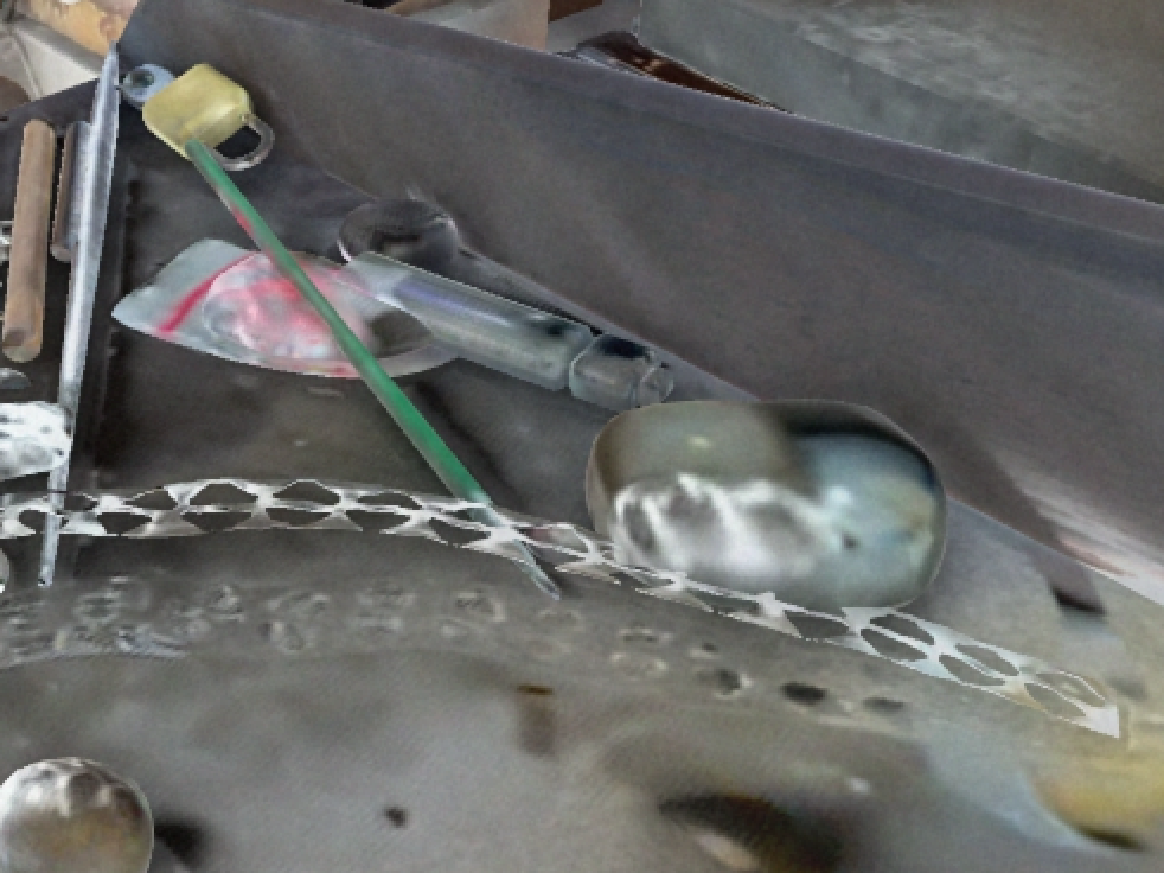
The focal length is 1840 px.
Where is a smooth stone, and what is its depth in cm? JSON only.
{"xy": [816, 482], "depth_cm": 35.6}
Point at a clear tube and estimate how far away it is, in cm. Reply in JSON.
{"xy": [525, 338], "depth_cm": 41.4}
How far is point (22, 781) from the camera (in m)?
0.29
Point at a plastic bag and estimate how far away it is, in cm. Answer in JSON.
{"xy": [247, 311], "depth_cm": 41.9}
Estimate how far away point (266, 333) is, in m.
0.41
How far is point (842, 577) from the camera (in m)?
0.35
